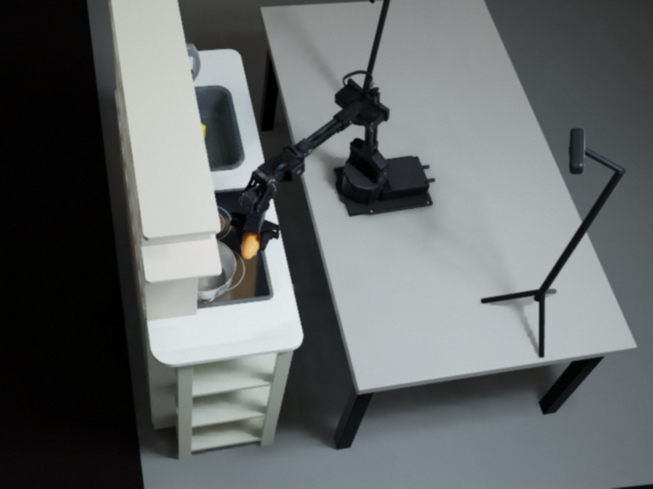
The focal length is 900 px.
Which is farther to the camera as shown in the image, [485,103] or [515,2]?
[515,2]

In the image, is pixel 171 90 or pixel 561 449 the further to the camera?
pixel 561 449

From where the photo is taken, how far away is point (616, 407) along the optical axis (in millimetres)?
2387

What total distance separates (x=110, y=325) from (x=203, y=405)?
1.406ft

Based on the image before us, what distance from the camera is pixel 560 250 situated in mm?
2098

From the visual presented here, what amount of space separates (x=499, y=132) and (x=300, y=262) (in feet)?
2.128

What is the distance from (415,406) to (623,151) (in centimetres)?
117.1

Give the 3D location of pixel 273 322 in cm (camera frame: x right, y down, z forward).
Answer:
(-10.4, 15.2, 176.4)

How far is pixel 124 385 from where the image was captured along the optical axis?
2233 mm

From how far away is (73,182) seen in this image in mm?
2543

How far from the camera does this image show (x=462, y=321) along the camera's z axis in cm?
195.8

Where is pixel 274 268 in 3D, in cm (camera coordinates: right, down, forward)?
(-10.6, 4.9, 183.1)

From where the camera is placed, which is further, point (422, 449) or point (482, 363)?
point (422, 449)

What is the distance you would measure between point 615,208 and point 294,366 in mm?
1137

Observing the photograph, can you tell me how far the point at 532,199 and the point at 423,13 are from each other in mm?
651

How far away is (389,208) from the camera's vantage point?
2088 mm

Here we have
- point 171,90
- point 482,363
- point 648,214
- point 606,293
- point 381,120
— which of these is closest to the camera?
point 171,90

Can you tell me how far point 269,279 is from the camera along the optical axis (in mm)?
1810

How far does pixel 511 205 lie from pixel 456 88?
1.234ft

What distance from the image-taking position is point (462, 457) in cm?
225.4

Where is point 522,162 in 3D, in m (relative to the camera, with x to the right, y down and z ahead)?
(0.483, -0.202, 2.230)

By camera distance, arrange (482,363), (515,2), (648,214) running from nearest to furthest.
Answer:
1. (482,363)
2. (648,214)
3. (515,2)

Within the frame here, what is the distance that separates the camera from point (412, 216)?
2094 mm
